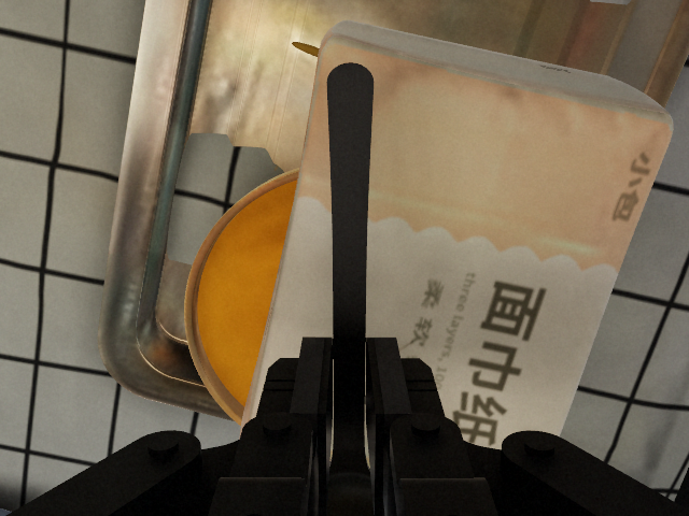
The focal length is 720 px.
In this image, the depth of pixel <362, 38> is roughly 18.2 cm.
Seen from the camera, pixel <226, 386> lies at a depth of 26.9 cm.
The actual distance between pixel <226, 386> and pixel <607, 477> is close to 18.0 cm.
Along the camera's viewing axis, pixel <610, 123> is 17.7 cm out.
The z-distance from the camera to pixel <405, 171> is 18.2 cm.
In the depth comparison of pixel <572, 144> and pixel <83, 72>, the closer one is pixel <572, 144>.
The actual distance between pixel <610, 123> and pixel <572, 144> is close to 1.0 cm.
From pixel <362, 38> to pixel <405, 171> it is 3.5 cm.
